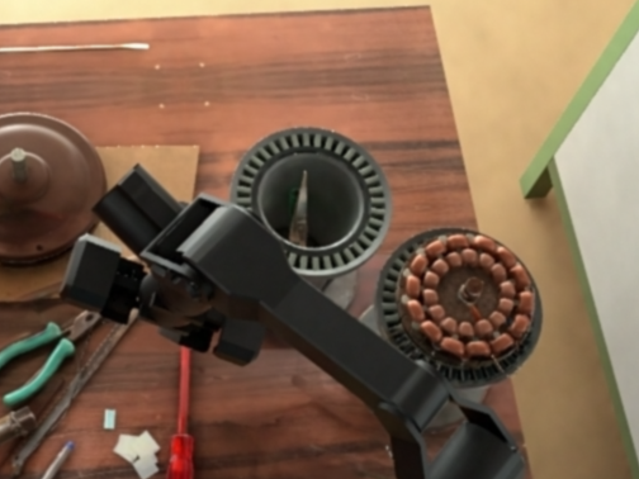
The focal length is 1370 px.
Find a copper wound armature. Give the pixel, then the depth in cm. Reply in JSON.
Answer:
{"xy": [438, 308], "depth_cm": 126.6}

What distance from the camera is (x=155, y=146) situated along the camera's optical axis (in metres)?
1.501

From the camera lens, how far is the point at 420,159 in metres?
1.558

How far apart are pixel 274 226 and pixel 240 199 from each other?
0.163m

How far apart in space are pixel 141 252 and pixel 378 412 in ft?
0.787

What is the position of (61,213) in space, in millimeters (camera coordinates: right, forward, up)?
(-267, 1406, 26)

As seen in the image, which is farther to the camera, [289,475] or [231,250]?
[289,475]

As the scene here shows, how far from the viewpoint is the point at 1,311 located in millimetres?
1412

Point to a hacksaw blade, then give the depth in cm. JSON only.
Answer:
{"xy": [112, 337], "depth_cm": 141.7}

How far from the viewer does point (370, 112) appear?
1571 millimetres

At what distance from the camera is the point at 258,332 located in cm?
124.0

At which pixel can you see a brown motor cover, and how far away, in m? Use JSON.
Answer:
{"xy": [34, 172], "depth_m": 1.413}

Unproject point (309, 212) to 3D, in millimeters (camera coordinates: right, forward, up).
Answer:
(-10, 1441, 29)

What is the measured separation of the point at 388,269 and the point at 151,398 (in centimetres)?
28.7

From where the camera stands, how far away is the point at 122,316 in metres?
1.227

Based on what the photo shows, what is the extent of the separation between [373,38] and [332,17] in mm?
54

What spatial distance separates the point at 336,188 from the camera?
1.374 m

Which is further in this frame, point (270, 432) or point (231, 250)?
point (270, 432)

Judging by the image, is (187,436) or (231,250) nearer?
(231,250)

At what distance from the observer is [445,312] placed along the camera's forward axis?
127.6cm
